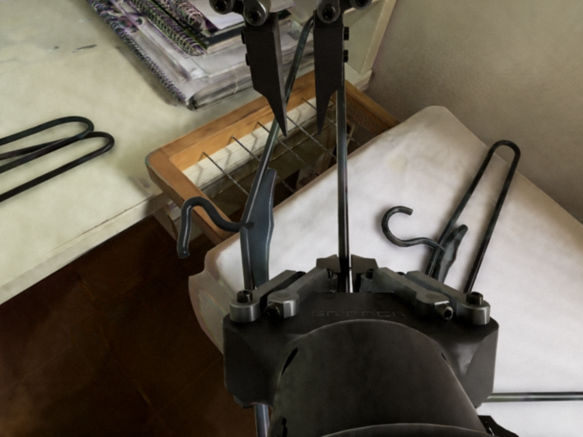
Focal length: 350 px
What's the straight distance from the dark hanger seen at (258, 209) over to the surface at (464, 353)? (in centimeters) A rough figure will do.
About 17 centimeters, straight-line.
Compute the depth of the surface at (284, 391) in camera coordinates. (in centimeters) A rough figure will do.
Around 8 centimeters.
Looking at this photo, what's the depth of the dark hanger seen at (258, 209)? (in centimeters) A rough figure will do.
About 24 centimeters.
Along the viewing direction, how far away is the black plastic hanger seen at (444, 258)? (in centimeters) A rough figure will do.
Depth: 33 centimeters.
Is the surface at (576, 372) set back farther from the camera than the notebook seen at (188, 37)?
Nope.
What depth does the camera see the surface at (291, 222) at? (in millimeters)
Approximately 335 millimeters.
